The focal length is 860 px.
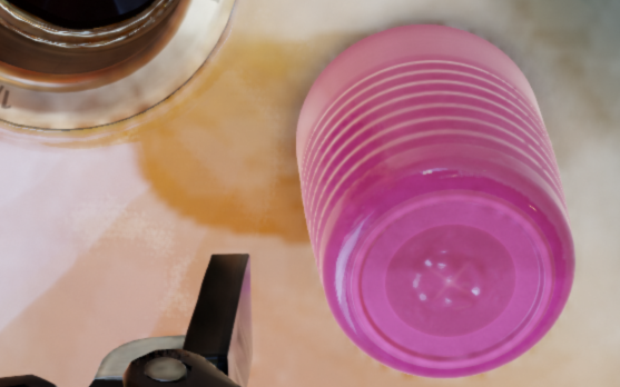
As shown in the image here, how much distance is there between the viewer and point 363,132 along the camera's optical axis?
204 mm

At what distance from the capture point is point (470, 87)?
21.2 centimetres

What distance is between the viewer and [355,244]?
0.611 ft

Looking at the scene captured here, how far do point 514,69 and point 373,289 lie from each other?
0.091 m

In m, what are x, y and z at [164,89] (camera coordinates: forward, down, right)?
(0.262, -0.032, -0.045)

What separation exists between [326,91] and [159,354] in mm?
137

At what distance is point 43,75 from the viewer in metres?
0.267

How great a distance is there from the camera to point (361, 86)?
225 mm

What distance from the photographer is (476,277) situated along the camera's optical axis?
0.189m

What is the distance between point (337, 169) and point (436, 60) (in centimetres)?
4.6

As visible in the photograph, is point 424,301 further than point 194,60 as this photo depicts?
No

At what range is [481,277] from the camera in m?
0.189

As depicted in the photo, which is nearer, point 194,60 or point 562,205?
point 562,205

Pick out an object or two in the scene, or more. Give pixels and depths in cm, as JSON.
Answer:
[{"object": "pink cup", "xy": [424, 121], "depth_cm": 19.6}]

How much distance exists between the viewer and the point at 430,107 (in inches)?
7.92

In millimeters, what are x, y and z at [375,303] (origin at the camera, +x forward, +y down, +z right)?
(193, 25, 15)

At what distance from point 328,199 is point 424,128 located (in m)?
0.028

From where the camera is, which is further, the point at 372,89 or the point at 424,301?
the point at 372,89
